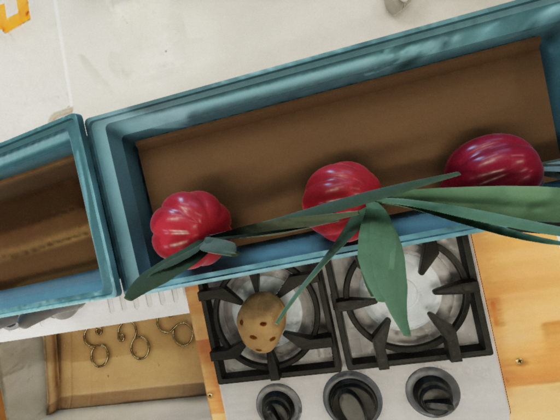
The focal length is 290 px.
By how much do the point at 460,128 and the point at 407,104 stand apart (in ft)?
0.106

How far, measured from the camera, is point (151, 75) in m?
0.991

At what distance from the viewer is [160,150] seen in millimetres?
179

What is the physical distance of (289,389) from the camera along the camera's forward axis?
314 mm

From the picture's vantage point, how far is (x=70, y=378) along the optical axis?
0.489 m

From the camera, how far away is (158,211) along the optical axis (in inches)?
5.48

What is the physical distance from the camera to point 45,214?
226 mm

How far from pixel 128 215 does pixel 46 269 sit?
0.420 feet

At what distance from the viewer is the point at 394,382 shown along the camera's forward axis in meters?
0.296

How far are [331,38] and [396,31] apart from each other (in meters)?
0.186

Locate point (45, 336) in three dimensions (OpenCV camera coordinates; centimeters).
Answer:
(-39.9, 21.6, 49.1)

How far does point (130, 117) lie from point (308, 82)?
3.87 inches

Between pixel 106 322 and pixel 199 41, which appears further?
pixel 199 41

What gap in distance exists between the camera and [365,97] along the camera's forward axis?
0.164m

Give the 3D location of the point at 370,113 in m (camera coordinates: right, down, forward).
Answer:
(0.052, -0.055, 0.164)

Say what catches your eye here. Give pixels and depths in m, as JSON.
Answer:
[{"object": "stove knob", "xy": [350, 402], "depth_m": 0.285}, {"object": "brown spotted food", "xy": [264, 329], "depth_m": 0.270}, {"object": "red vegetable", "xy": [192, 242], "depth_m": 0.134}]

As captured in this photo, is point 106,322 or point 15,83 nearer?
point 106,322

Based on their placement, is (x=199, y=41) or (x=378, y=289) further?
(x=199, y=41)
